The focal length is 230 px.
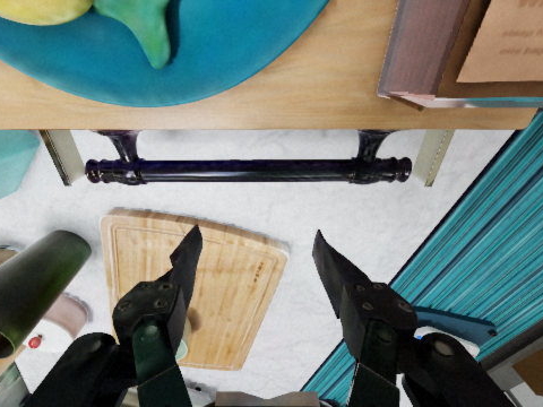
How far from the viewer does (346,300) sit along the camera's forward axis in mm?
109

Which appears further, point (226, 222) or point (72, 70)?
point (226, 222)

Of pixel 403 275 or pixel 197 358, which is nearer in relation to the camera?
pixel 403 275

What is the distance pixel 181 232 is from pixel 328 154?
0.801 ft

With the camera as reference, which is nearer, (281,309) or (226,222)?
(226,222)

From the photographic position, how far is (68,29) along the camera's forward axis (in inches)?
4.79

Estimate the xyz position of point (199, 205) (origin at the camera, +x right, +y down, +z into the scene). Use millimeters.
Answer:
(-112, 3, 346)

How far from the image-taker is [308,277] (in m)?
0.434

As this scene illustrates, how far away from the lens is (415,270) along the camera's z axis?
45.3cm

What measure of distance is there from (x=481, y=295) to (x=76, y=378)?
64.2 cm

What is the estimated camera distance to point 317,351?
1.842 ft

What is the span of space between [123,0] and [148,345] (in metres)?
0.157

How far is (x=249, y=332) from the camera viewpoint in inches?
19.02

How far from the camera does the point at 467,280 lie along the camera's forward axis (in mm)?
463

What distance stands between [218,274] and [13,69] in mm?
338

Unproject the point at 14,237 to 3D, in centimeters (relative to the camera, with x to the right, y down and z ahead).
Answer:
(-43.9, 5.9, 36.1)

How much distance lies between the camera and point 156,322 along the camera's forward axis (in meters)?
0.088
